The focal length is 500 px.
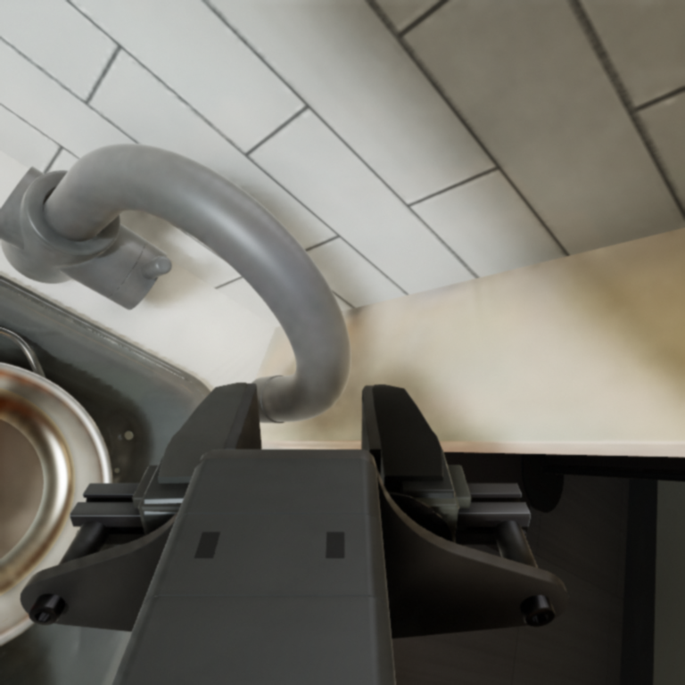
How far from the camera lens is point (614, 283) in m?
0.159

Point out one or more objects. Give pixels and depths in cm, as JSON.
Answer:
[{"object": "gray cylinder", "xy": [148, 270], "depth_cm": 21.1}, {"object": "tap spout", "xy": [197, 193], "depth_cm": 14.0}]

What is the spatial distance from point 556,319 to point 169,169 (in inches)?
5.13

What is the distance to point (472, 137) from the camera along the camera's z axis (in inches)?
5.75

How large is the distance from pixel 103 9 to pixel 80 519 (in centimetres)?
14.0

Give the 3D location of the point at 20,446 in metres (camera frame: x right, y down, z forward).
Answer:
(-0.170, 0.055, 0.263)

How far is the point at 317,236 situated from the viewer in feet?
0.698

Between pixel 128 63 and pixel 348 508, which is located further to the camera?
pixel 128 63

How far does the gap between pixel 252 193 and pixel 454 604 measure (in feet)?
0.533

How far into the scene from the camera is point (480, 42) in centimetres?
12.1

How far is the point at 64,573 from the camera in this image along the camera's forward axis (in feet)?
0.292

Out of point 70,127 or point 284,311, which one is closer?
point 284,311

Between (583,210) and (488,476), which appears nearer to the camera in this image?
(583,210)

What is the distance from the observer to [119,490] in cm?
11.3

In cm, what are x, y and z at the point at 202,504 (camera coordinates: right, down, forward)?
(-1.9, 2.2, 6.8)

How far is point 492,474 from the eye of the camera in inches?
55.04

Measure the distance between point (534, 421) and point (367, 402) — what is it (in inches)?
2.28

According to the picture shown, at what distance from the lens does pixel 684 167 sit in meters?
0.134
